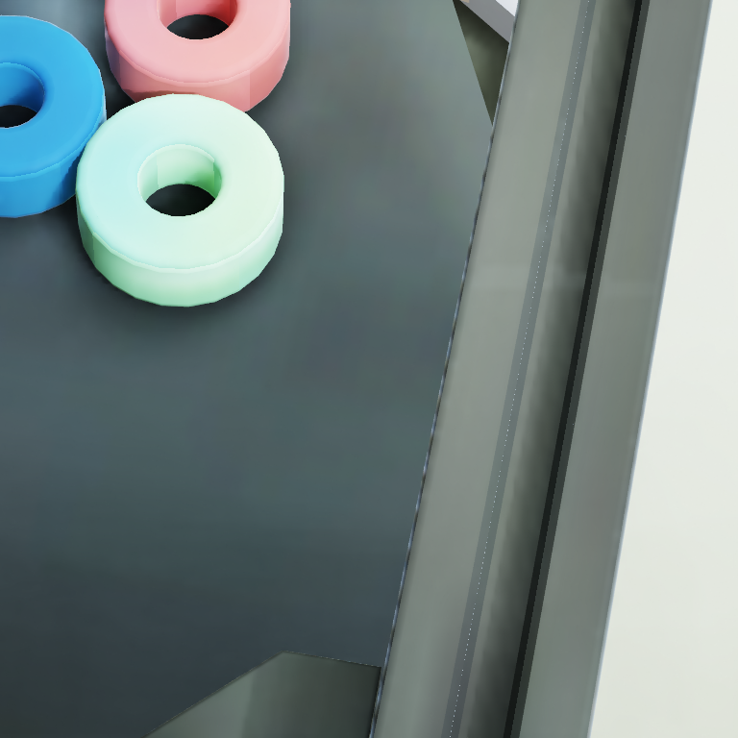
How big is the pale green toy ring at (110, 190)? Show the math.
Real size ≈ 3.9 cm
Edges: (179, 94), (179, 306)
Apparent size = 306 − 94 = 212 px
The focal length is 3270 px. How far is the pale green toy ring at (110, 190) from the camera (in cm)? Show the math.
Depth = focal length × real size ÷ apparent size = 3270 × 3.9 ÷ 212 = 60.2 cm
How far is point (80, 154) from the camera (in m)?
0.60
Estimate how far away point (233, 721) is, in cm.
32.1
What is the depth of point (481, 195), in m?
0.33
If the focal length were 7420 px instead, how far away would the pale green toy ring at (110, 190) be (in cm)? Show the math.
Depth = focal length × real size ÷ apparent size = 7420 × 3.9 ÷ 212 = 136.5 cm
